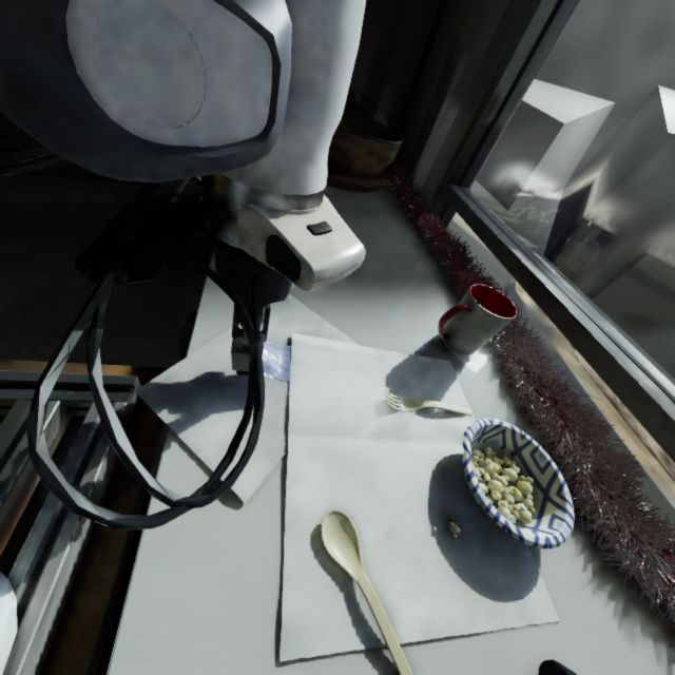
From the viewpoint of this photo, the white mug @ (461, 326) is 0.49 meters away.
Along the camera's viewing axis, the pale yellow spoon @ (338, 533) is 0.29 meters out.
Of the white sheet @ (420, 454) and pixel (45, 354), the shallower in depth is the white sheet @ (420, 454).
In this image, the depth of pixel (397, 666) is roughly 0.23 meters.
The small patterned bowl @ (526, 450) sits 0.39 meters from the camera.
